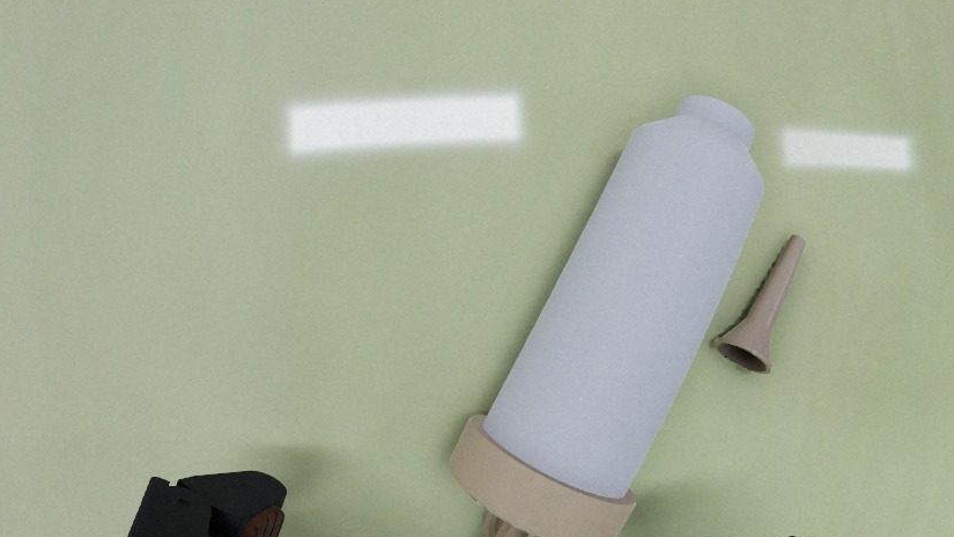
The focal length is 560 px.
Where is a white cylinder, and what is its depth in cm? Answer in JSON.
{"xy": [533, 472], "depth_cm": 13.2}
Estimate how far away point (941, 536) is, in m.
0.234
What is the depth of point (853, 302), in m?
0.208
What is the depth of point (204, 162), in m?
0.160
